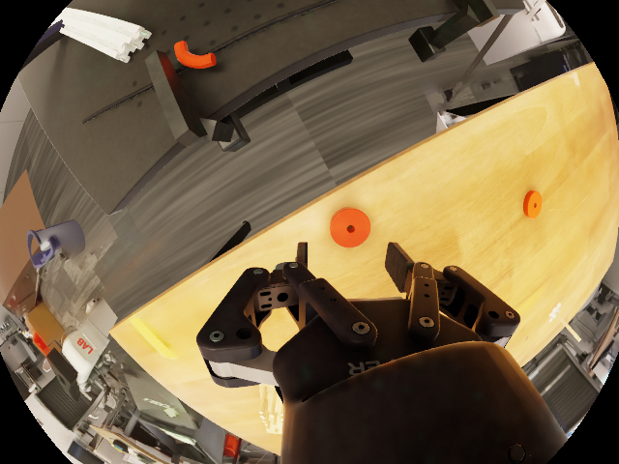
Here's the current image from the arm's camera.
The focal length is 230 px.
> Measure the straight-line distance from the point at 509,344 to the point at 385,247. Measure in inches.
14.6
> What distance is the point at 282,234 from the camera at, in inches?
8.3
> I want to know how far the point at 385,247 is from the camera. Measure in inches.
8.4
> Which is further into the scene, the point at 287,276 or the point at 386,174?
point at 386,174
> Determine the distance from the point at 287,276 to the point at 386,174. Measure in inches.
5.3
